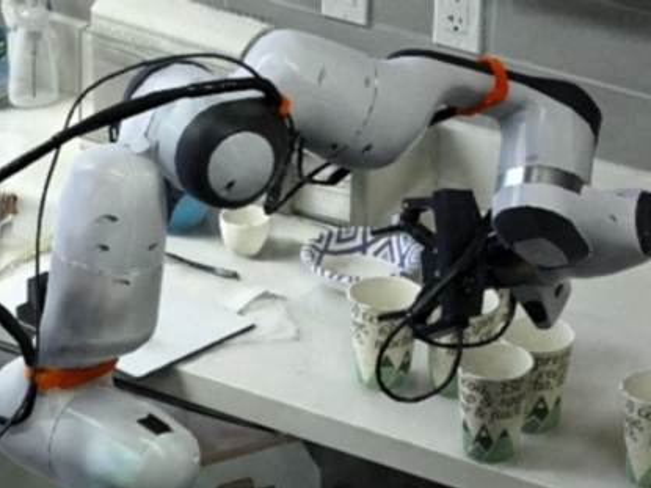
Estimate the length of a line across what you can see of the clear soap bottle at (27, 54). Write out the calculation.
Real span ≈ 5.6 cm
Endpoints: (12, 54), (54, 54)
Apparent span = 54 − 12 = 42 px
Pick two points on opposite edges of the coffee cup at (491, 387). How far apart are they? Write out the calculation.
Real span ≈ 13.6 cm
Endpoints: (478, 461), (500, 342)
Apparent span = √((500 − 478)² + (461 − 342)²) = 121 px
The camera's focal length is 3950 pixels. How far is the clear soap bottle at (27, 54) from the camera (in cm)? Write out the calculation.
Depth = focal length × real span ÷ apparent span = 3950 × 5.6 ÷ 42 = 526.7 cm
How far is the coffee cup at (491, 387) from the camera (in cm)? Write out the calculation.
Depth = focal length × real span ÷ apparent span = 3950 × 13.6 ÷ 121 = 444.0 cm
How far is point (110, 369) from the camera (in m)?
3.903
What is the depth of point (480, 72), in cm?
394.5
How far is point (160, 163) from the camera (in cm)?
378.4
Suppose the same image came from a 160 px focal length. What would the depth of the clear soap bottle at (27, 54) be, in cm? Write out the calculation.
Depth = focal length × real span ÷ apparent span = 160 × 5.6 ÷ 42 = 21.3 cm
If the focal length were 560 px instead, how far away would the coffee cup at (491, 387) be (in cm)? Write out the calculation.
Depth = focal length × real span ÷ apparent span = 560 × 13.6 ÷ 121 = 62.9 cm
